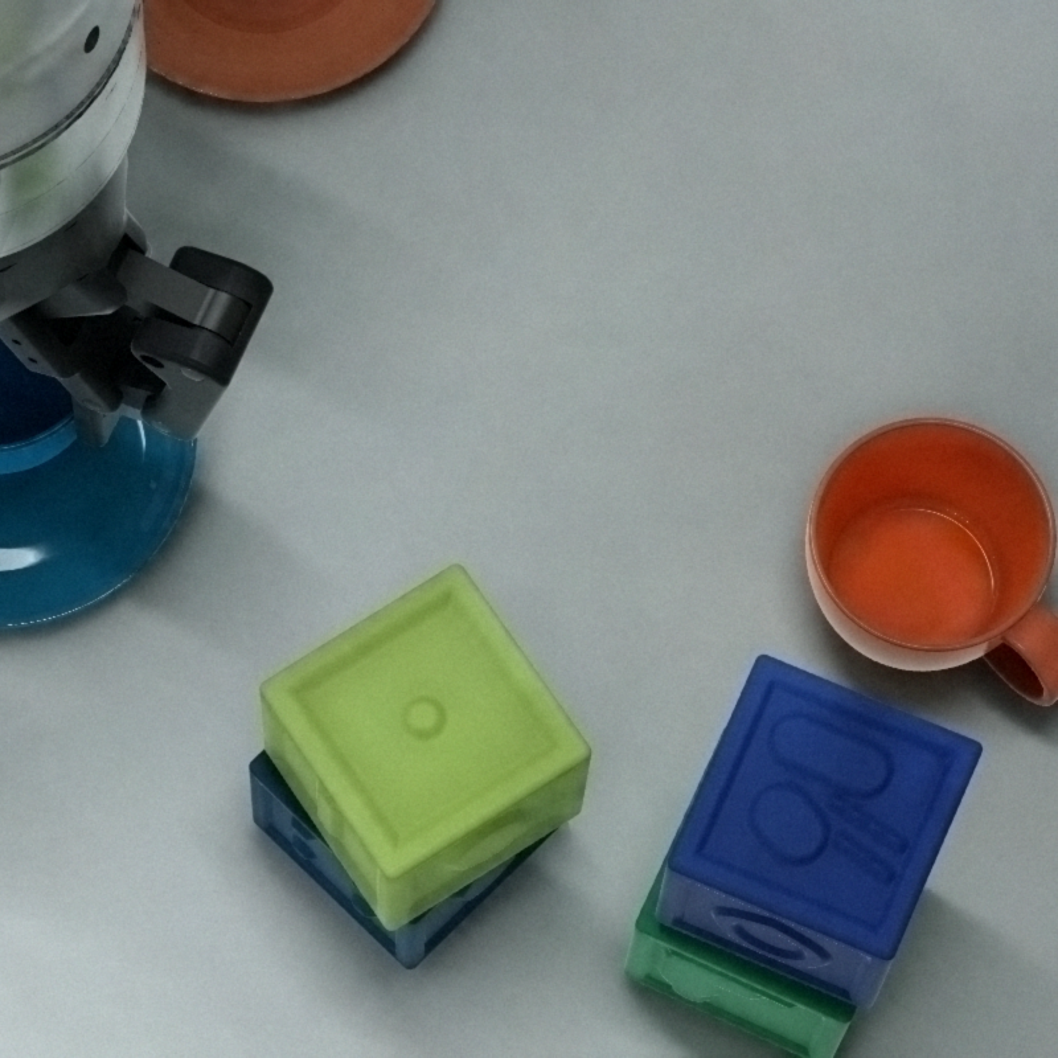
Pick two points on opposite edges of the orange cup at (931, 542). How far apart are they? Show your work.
Actual size ≈ 6.1 cm
Edges: (931, 418), (931, 670)
Size in pixels = 670 - 418 = 252 px
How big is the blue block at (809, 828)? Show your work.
Actual size ≈ 5.3 cm
Edges: (702, 782), (926, 878)
Size in pixels = √((926 - 702)² + (878 - 782)²) = 244 px
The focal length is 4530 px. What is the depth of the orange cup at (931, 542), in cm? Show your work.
Distance = focal length × actual size / size in pixels = 4530 × 6.1 / 252 = 109.7 cm
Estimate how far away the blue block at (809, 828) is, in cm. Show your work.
Distance = focal length × actual size / size in pixels = 4530 × 5.3 / 244 = 98.4 cm
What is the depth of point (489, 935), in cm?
109.2
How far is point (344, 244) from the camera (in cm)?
114.8
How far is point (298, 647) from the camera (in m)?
1.12
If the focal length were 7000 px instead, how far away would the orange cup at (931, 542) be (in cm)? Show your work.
Distance = focal length × actual size / size in pixels = 7000 × 6.1 / 252 = 169.4 cm
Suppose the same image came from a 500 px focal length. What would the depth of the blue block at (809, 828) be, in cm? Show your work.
Distance = focal length × actual size / size in pixels = 500 × 5.3 / 244 = 10.9 cm
